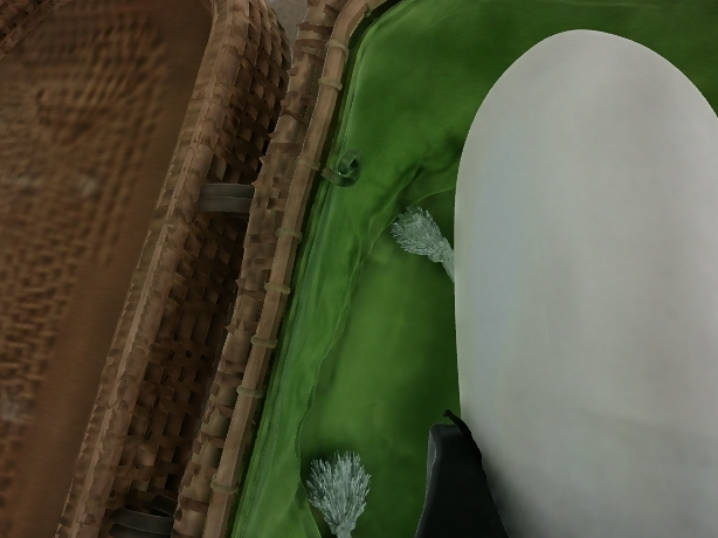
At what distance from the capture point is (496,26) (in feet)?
0.627

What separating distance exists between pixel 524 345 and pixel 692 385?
2.2cm

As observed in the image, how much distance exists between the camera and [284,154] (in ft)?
0.509

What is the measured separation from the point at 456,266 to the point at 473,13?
9.8 cm

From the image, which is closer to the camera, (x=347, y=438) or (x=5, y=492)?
(x=5, y=492)

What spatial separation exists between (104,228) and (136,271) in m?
0.055

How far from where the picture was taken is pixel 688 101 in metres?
0.105

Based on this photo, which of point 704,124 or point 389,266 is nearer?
point 704,124

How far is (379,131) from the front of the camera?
220 mm

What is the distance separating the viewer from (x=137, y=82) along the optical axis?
0.230m

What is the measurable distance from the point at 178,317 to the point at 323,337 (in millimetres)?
65

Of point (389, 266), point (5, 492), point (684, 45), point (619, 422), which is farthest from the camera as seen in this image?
point (389, 266)

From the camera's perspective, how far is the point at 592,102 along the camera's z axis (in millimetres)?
104

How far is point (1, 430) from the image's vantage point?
0.211 m

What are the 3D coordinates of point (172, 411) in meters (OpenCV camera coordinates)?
(-0.049, 0.038, 0.175)

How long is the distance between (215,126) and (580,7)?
0.102 m

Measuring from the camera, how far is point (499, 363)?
99 millimetres

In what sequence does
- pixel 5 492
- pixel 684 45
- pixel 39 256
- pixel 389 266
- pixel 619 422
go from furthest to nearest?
pixel 389 266
pixel 39 256
pixel 5 492
pixel 684 45
pixel 619 422

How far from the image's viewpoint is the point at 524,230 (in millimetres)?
101

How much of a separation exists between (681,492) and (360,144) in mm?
159

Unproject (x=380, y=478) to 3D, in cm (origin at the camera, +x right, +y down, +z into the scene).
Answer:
(0.8, 7.9, 24.9)

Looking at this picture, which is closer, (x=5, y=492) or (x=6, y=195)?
(x=5, y=492)

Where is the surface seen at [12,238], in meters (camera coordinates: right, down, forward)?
(-0.122, -0.011, 0.234)
